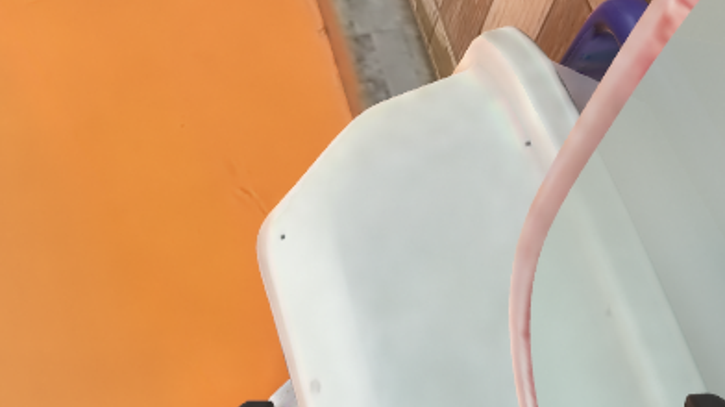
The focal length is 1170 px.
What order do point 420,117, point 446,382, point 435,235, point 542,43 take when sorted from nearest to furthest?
point 446,382 < point 435,235 < point 420,117 < point 542,43

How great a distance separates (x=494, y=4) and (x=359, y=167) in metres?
0.313

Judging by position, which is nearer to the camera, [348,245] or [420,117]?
[348,245]

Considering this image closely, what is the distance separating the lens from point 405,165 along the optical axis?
13.74 inches

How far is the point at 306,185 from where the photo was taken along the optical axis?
13.96 inches

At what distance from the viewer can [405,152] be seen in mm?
352

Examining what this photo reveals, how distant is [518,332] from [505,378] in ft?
0.261

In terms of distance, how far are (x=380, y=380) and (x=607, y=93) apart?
0.147m

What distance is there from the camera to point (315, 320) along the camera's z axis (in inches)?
13.00

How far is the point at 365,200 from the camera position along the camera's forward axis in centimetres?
34.4

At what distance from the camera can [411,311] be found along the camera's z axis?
0.319 metres

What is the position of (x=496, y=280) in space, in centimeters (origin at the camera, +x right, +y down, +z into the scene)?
(3.7, 2.1, 32.1)

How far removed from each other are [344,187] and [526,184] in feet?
0.176

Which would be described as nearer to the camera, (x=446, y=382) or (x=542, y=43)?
(x=446, y=382)

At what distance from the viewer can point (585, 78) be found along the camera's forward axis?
38.1cm

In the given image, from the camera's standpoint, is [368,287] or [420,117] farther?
[420,117]

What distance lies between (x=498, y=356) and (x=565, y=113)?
0.254 feet

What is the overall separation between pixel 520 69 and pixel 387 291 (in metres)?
0.082

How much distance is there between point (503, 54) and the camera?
36.2 cm

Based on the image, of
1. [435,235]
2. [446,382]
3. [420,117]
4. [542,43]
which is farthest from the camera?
[542,43]

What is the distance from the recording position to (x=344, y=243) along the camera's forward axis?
33.7 cm

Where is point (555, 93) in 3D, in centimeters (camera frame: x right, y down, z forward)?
(5.7, -3.3, 34.6)

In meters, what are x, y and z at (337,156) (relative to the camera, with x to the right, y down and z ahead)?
(-0.008, -0.014, 0.358)
